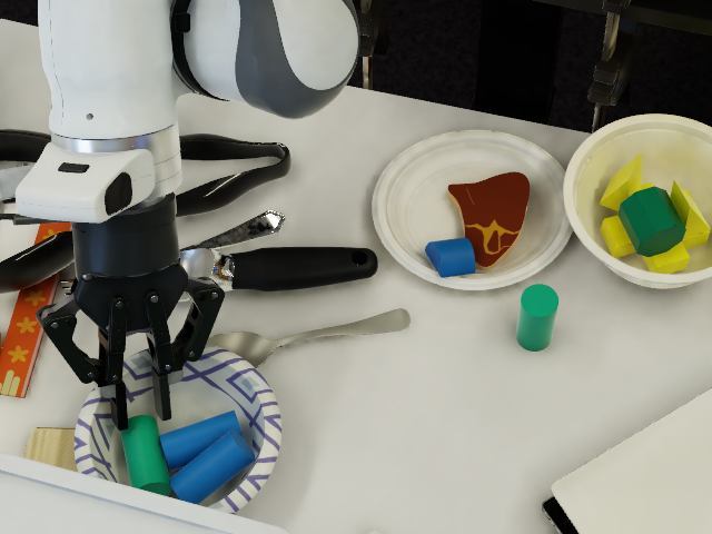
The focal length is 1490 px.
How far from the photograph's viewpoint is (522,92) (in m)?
1.481

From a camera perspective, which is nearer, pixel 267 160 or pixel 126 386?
pixel 126 386

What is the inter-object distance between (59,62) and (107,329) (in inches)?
7.87

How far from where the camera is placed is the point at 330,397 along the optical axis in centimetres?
114.5

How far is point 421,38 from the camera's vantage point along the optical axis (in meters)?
2.251

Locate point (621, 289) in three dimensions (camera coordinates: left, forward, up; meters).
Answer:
(-0.211, 1.185, -0.018)

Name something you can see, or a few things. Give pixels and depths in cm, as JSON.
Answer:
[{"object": "black handled utensil", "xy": [310, 261], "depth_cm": 117.6}, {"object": "blue cylinder", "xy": [228, 460], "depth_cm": 107.4}, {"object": "brown toy food", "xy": [494, 239], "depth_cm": 119.2}, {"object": "silver spoon", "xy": [382, 323], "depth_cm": 117.3}, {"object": "dark green faceted block", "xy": [651, 233], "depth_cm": 114.1}]

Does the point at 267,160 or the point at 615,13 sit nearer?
the point at 615,13

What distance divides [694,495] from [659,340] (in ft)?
0.496

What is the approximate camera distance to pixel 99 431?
110.5 centimetres

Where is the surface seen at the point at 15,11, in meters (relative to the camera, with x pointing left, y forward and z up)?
(0.524, 2.297, 0.393)

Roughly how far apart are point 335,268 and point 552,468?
0.230m

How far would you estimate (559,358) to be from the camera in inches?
45.53

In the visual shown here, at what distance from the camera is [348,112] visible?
127.8 centimetres

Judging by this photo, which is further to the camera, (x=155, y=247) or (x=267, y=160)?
(x=267, y=160)

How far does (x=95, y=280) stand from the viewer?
1.052 meters

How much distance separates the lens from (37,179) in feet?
3.227

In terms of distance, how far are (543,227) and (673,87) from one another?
1.057 meters
